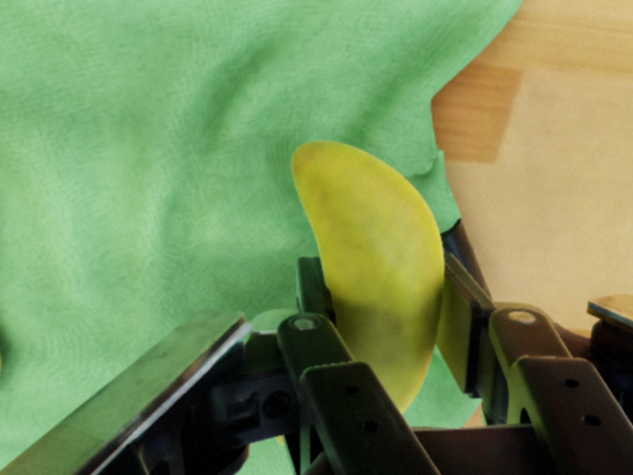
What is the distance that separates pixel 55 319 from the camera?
20.2 centimetres

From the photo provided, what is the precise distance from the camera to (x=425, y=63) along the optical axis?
17.3cm

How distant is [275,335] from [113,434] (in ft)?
0.168

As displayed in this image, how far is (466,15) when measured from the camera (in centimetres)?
16.9

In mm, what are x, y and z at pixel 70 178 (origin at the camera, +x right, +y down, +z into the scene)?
(-74, -18, 176)

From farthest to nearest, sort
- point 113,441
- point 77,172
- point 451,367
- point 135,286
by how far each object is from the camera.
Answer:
point 135,286
point 77,172
point 451,367
point 113,441

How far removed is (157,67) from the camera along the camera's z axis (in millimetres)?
165

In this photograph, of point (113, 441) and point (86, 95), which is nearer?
point (113, 441)

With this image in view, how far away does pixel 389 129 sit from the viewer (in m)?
0.178

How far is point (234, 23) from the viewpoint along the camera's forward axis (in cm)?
16.1

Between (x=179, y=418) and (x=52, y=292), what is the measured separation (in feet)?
0.382

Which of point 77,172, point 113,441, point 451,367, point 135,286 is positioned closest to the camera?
point 113,441

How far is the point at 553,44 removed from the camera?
18.0cm

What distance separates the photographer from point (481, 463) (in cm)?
9.2

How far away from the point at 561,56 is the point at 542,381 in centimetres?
11.7

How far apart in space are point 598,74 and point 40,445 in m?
0.177

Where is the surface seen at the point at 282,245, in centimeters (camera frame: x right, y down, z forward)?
(-1.1, 0.2, 19.4)

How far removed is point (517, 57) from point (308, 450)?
13.1cm

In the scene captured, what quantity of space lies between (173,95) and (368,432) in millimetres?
113

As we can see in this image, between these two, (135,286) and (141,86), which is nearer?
(141,86)

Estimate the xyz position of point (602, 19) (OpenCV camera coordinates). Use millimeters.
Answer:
(81, -62, 178)

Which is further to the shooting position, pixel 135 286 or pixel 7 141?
pixel 135 286

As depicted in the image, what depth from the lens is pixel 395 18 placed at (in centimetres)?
16.4
